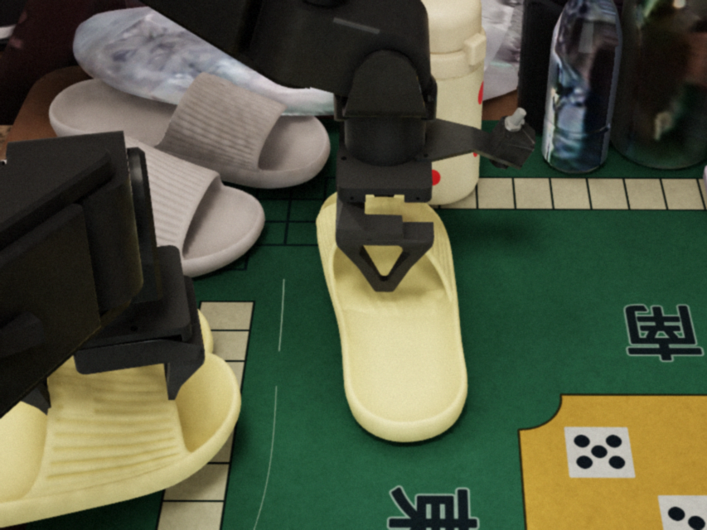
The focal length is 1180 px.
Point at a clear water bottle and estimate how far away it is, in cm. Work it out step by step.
Location: (588, 60)
Opposite edges: (547, 82), (616, 89)
Apparent size = √((616 - 547)² + (89 - 82)²) = 69 px
True size ≈ 5.7 cm
Distance from the camera = focal length × true size / apparent size = 1180 × 5.7 / 69 = 97.5 cm
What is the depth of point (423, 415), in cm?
80.4
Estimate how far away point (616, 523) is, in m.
0.762
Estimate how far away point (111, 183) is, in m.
0.540
